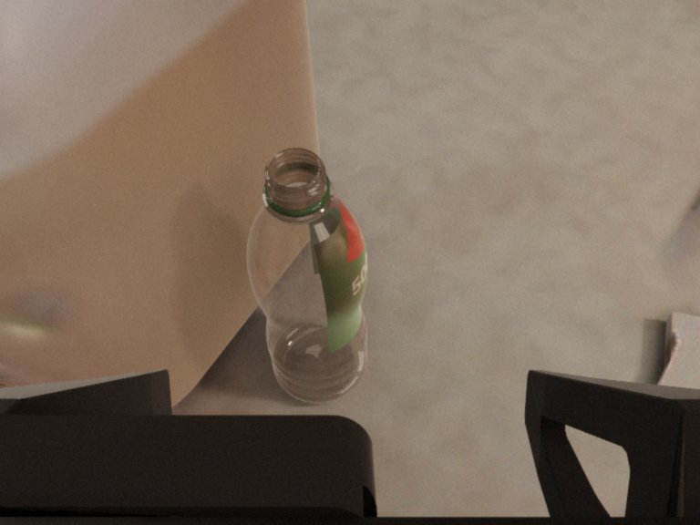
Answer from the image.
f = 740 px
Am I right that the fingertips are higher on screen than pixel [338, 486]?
Yep.
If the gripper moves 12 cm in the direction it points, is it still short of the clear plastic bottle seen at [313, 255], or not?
Yep.
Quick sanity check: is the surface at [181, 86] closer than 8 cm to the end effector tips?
Nope.
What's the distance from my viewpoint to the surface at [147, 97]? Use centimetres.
31.1
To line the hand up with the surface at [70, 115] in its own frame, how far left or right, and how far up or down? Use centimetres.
10.5 to the left, 5.9 up
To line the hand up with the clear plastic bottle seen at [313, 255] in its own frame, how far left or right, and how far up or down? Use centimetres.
1.7 to the left, 1.0 down
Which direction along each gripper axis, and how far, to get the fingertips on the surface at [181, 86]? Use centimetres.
7.4 to the left, 6.7 up, 16.8 forward
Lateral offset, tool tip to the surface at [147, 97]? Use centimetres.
8.5 to the left
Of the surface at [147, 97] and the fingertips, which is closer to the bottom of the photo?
The fingertips.
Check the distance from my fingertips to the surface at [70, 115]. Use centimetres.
16.6
